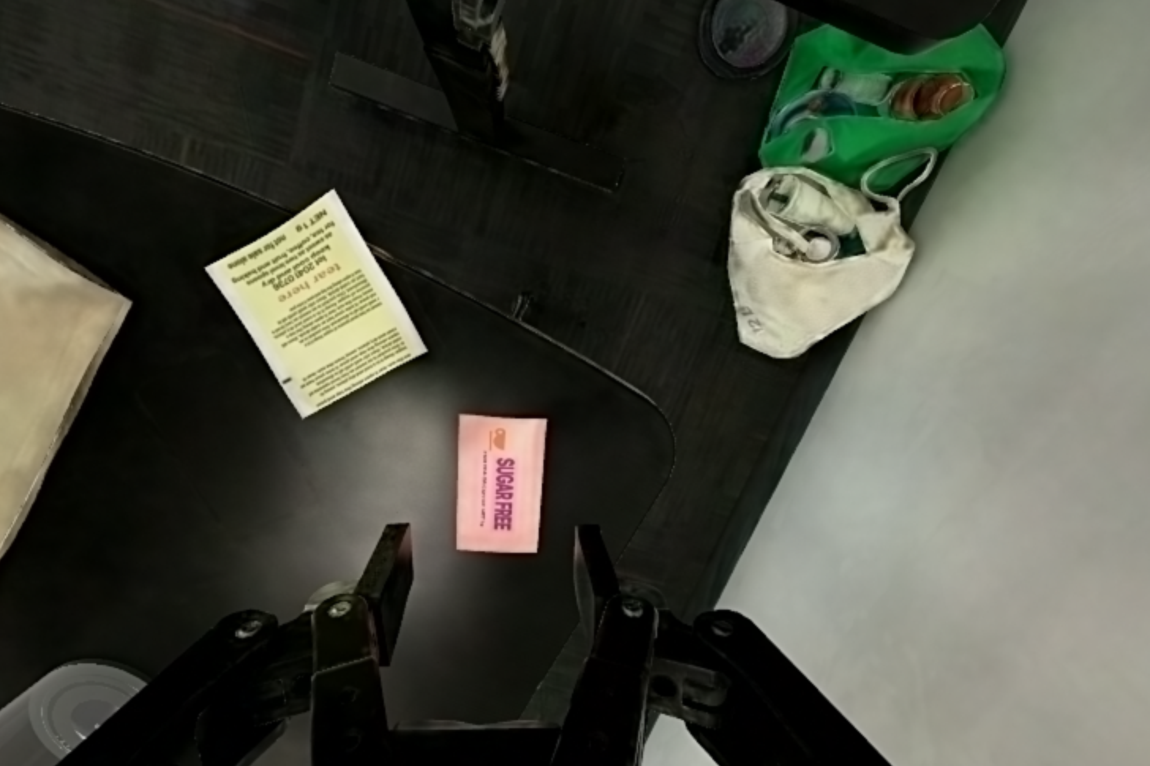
[request] Does the pink packet at pixel (492, 450) stretch wider than 2 centimetres? Yes or no?
[reply] Yes
[request] Does the yellow packet at pixel (334, 302) stretch wider than 4.3 centimetres? Yes or no?
[reply] Yes
[request] In this image, which is closer: the white bag at pixel (838, 237) or the pink packet at pixel (492, 450)?
[reply] The pink packet
[request] Checking: how far is the yellow packet at pixel (334, 302) from my camera right now in centimeters? No need to be exact. Say it as you would aloud.
[reply] Nineteen centimetres
